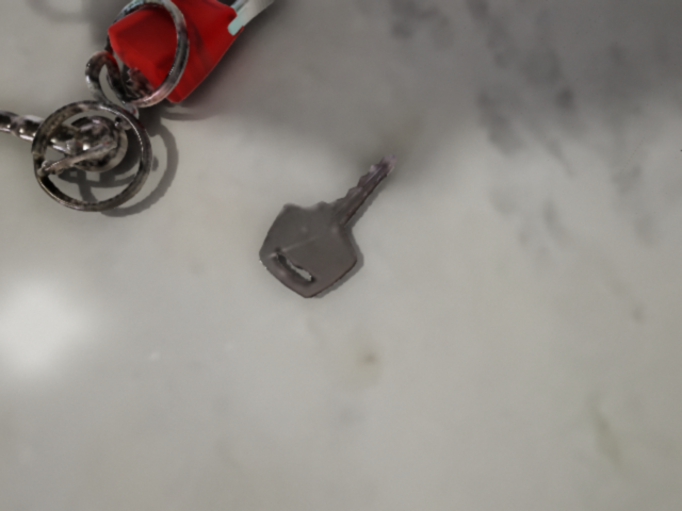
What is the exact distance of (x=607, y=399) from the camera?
10.4 cm

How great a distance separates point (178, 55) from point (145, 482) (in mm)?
104

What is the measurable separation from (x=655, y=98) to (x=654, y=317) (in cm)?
6.3

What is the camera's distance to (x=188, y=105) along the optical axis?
11.4cm

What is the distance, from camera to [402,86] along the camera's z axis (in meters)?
0.116

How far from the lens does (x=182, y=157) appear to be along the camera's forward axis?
0.112 meters

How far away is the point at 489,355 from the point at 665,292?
51 mm

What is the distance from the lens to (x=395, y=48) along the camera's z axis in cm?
11.8

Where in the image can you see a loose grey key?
[321,246]

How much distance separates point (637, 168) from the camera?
0.114m

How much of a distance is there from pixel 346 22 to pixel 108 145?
7.4cm

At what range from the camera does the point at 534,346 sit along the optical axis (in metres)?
0.106

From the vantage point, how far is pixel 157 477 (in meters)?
0.100

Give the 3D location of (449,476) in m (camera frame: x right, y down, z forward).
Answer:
(0.027, 0.055, 0.101)

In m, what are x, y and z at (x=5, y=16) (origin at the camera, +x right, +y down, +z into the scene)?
(-0.096, -0.069, 0.118)
